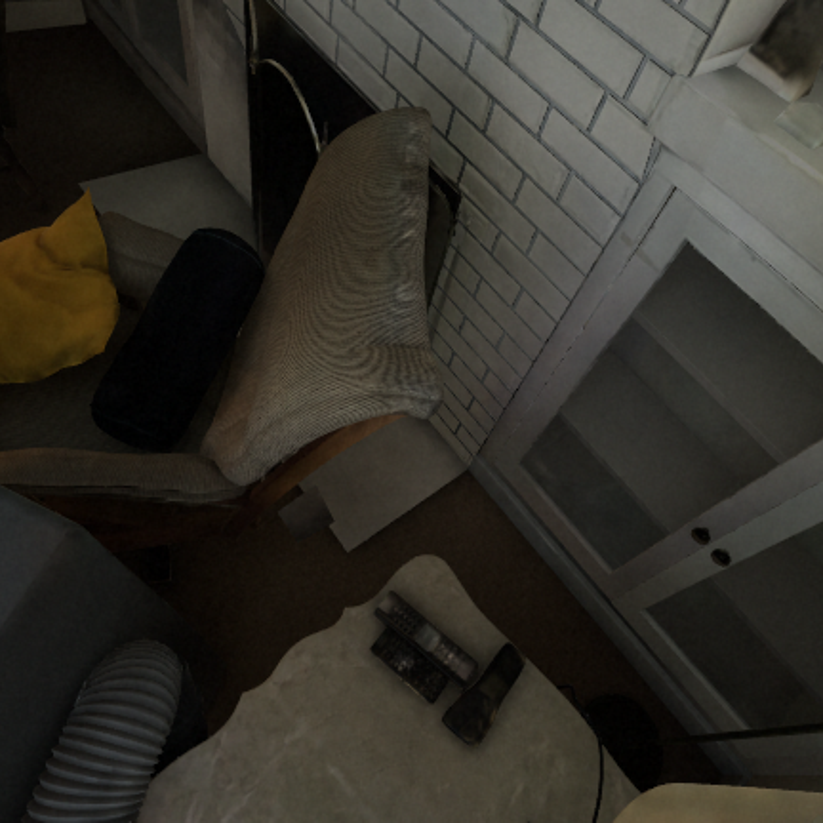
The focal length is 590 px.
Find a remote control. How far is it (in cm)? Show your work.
Position in the image: (456, 656)
Edges: (381, 601), (470, 677)
Size in the image = √((470 - 381)² + (677 - 601)²) = 117 px
Actual size ≈ 18.5 cm
Depth = focal length · actual size / size in the image = 590 · 18.5 / 117 = 93.3 cm
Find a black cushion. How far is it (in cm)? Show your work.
Position in the image: (149, 370)
Edges: (124, 442), (236, 234)
Size in the image = √((236 - 124)² + (442 - 234)²) = 236 px
Actual size ≈ 43.9 cm
Depth = focal length · actual size / size in the image = 590 · 43.9 / 236 = 109.8 cm
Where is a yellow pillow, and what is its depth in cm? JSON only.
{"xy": [31, 326], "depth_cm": 101.9}
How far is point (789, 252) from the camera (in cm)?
83.2
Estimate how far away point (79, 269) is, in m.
1.108
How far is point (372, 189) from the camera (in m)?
0.874
